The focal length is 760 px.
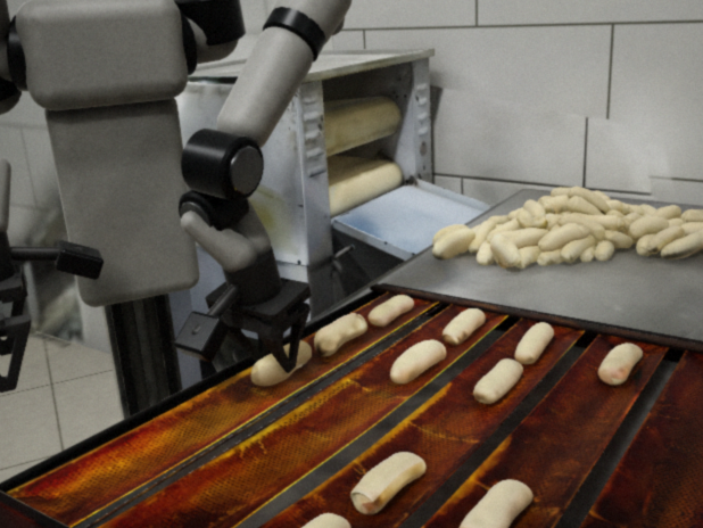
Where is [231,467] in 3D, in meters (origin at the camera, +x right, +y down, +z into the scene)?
(-0.111, 0.187, 0.704)

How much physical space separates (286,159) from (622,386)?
0.796 meters

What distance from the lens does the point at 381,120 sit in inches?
66.43

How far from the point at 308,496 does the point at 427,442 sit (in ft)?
0.502

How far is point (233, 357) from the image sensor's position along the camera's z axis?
1.737 meters

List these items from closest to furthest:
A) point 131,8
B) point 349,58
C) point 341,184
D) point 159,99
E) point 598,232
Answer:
1. point 131,8
2. point 159,99
3. point 598,232
4. point 341,184
5. point 349,58

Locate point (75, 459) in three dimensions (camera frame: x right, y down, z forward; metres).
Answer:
(-0.256, 0.181, 0.708)

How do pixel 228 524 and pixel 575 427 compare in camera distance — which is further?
pixel 575 427

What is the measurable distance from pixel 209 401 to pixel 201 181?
24.7 centimetres

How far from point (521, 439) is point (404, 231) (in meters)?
0.856

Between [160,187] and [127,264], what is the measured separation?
0.118m

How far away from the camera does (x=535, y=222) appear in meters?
1.320

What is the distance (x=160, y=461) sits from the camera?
71.5 cm

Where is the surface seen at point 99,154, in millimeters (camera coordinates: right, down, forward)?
(-333, -145, 1007)

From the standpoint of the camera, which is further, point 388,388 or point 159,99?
point 159,99

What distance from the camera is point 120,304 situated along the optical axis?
119.5 centimetres

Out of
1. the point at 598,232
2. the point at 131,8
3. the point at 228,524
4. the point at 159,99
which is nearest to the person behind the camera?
the point at 228,524

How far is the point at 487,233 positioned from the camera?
1386 mm

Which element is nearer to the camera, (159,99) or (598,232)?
(159,99)

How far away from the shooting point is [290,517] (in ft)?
2.047

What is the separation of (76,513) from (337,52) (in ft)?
4.852

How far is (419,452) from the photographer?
28.99 inches

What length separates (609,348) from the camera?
942 mm
